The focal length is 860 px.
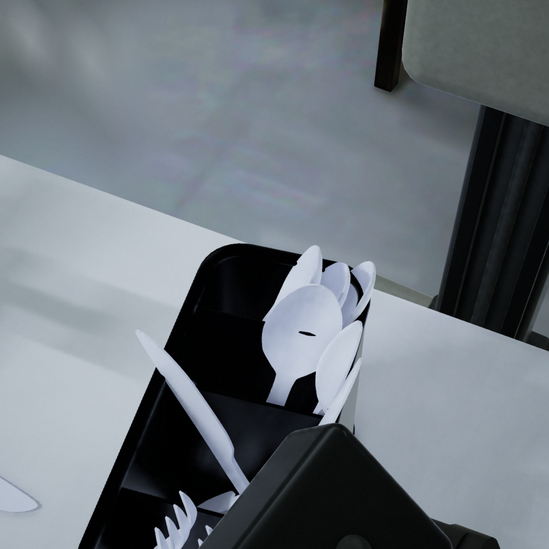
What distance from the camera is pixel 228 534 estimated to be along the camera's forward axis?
17.5cm

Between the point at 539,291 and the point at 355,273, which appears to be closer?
the point at 355,273

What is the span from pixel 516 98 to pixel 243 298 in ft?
0.779

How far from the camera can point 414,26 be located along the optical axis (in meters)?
0.552

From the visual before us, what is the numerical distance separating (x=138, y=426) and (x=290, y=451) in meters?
0.175

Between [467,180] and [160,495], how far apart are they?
49.9cm

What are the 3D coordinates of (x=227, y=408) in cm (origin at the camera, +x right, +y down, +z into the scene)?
(-2.1, 5.8, 37.4)

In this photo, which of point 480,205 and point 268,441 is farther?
point 480,205

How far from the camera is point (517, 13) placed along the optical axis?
1.659 ft

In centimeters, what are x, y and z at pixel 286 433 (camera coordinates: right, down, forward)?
(0.5, 7.0, 37.6)

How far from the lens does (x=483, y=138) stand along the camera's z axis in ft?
2.412

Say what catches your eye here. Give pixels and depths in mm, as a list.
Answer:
- white fork [175,543]: 298 mm
- white spoon [329,387]: 350 mm

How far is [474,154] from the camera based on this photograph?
772 mm

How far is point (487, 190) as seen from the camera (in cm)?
79.6

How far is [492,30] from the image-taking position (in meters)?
0.522

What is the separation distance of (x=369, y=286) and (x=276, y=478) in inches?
7.68

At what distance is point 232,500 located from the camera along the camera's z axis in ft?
1.211
